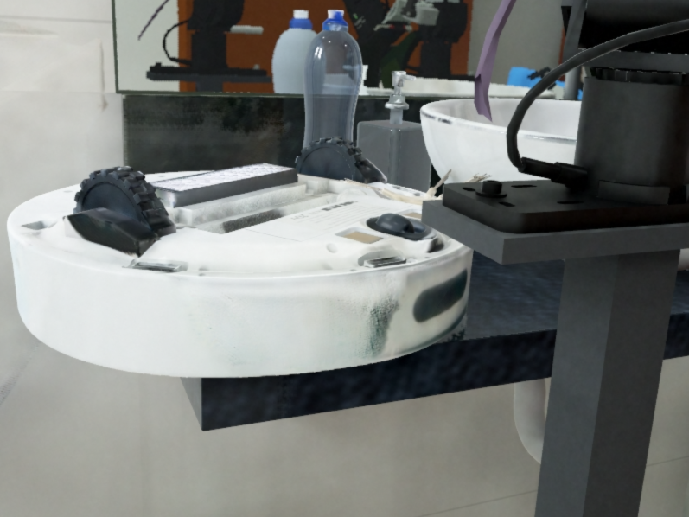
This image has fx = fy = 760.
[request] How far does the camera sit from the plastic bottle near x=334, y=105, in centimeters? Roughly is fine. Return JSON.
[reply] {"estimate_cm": 82}
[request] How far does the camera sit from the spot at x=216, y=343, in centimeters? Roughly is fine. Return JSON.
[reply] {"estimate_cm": 46}
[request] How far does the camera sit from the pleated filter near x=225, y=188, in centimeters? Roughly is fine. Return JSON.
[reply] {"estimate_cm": 60}
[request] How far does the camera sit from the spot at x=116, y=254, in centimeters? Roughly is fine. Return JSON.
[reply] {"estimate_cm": 48}
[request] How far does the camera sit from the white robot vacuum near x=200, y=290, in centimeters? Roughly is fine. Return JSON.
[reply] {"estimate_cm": 44}
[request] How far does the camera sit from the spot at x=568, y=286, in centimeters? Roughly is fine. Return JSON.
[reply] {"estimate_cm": 43}
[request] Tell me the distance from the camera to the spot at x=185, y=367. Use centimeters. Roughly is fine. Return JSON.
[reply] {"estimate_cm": 46}
